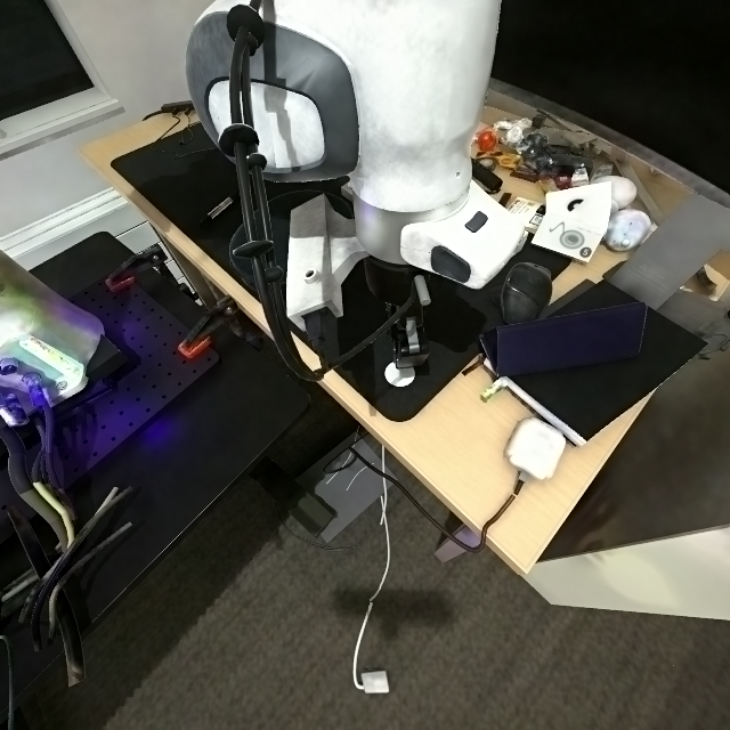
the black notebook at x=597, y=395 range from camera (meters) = 0.38
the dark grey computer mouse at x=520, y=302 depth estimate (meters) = 0.45
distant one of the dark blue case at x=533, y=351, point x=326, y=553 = point x=326, y=553
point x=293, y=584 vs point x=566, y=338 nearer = point x=566, y=338
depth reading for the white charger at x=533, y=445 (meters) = 0.37
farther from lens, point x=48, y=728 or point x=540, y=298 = point x=48, y=728
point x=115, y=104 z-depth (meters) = 0.94
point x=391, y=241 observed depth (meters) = 0.26
